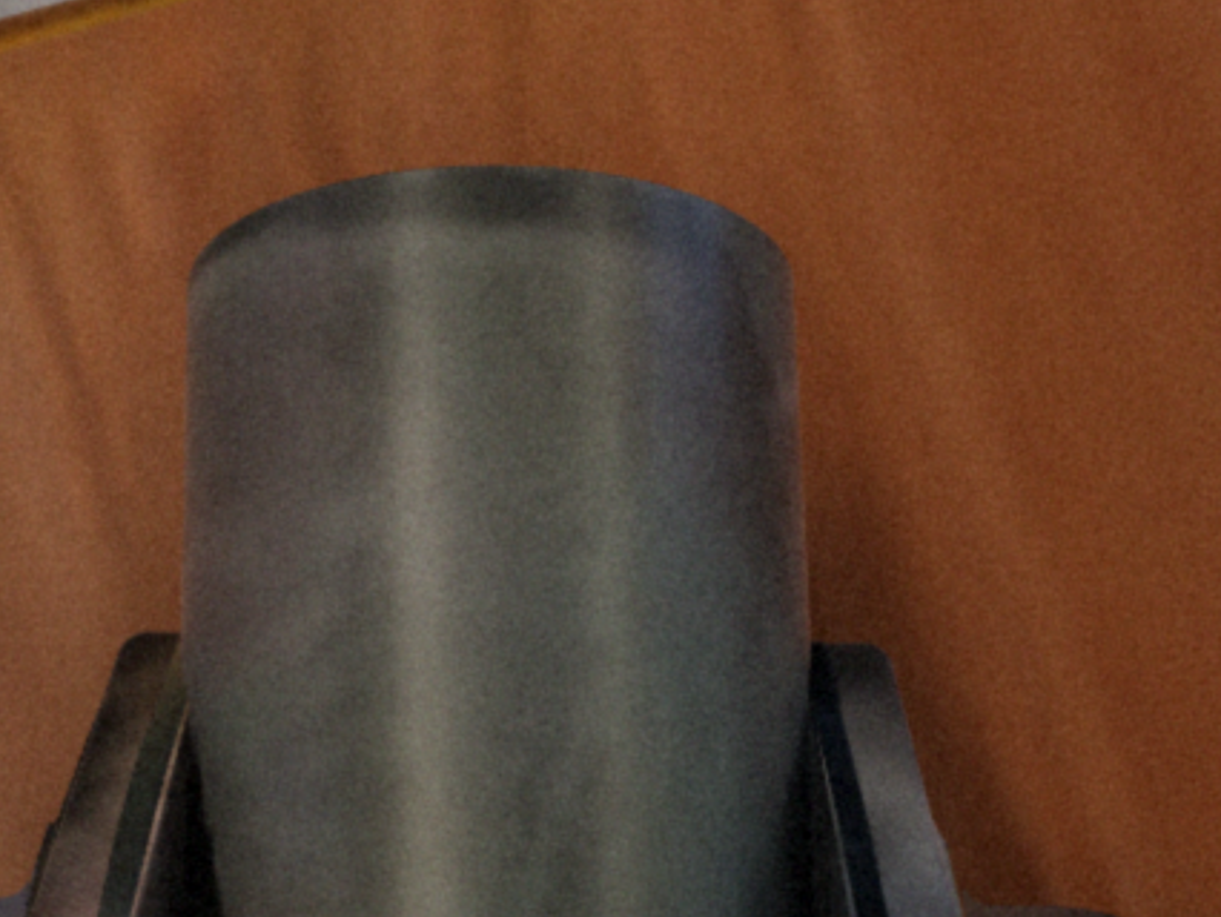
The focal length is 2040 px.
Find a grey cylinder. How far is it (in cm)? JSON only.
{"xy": [554, 674], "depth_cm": 12.0}
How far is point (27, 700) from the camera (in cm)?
18.0
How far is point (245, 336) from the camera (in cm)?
13.2
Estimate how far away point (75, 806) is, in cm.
12.3
